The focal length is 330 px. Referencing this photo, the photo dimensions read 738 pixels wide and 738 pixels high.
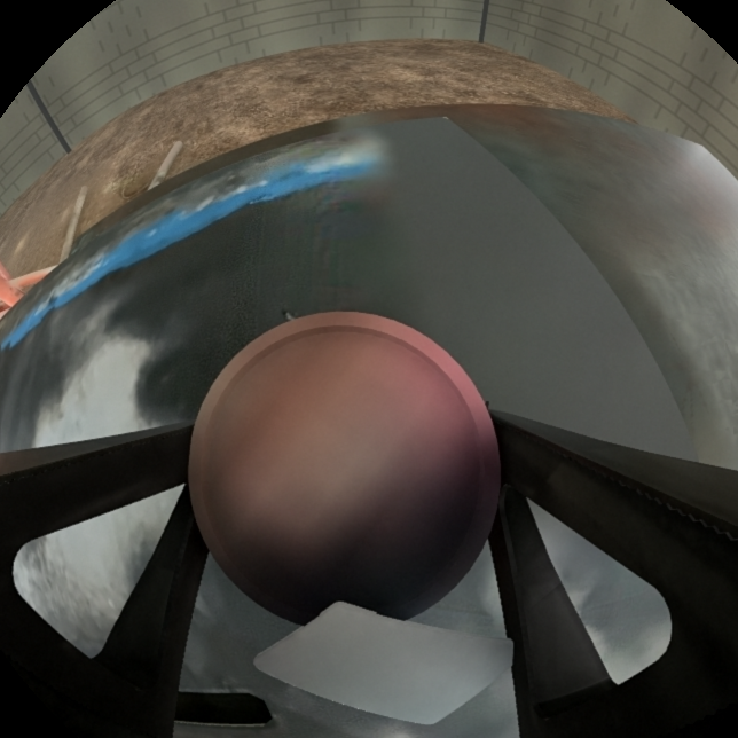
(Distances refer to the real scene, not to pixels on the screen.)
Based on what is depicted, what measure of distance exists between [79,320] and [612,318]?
1.070 feet

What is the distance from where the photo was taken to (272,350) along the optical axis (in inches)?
2.45

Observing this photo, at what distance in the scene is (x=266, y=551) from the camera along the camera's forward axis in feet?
0.165

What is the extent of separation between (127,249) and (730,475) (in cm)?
28.4

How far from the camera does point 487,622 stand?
0.290ft

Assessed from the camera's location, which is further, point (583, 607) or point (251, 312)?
point (251, 312)

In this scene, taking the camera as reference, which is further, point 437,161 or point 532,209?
point 437,161

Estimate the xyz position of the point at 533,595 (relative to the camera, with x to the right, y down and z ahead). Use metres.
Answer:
(0.027, 0.038, 0.040)

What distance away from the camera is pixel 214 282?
6.17 inches

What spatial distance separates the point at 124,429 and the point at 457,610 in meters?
0.168

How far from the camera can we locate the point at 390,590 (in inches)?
1.84

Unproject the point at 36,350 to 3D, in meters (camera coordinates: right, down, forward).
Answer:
(-0.257, -0.019, 0.157)

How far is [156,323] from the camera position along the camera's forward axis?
0.492ft

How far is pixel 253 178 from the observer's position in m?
0.195

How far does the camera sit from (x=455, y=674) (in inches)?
1.43

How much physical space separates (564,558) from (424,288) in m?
0.132

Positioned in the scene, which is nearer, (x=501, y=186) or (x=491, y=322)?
(x=491, y=322)

